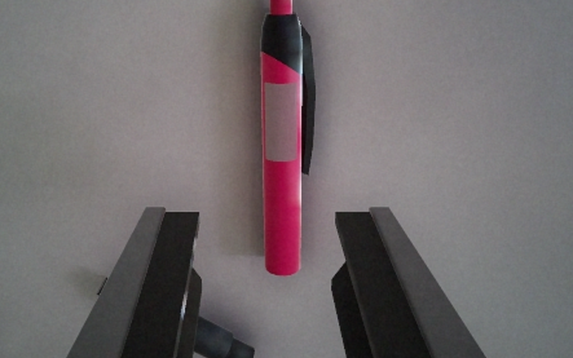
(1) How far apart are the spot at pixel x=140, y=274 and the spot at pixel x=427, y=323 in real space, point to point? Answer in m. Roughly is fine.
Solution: Approx. 0.05m.
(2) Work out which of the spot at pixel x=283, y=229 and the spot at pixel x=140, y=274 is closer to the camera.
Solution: The spot at pixel x=140, y=274.
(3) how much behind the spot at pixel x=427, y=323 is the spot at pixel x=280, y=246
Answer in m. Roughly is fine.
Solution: Approx. 0.08m.
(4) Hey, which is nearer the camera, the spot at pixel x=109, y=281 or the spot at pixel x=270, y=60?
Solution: The spot at pixel x=109, y=281.
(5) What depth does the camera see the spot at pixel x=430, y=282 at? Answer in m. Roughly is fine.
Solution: Approx. 0.10m.
